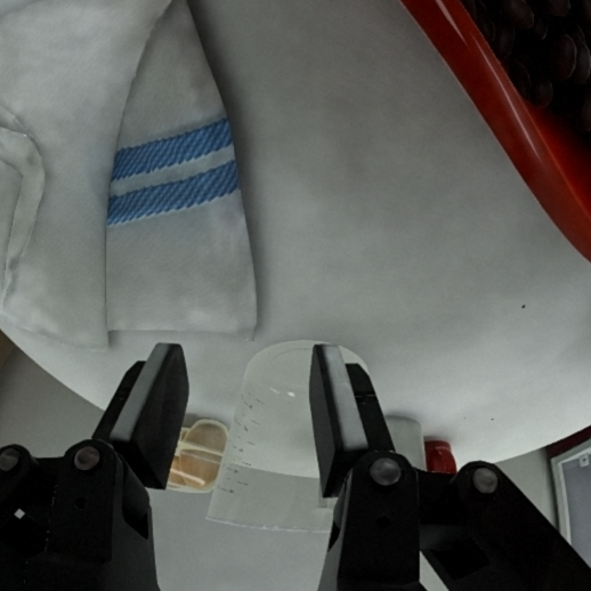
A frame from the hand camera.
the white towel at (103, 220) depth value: 94 millimetres
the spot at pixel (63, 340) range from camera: 165 millimetres
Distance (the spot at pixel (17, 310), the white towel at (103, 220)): 133 millimetres
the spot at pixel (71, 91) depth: 59 millimetres
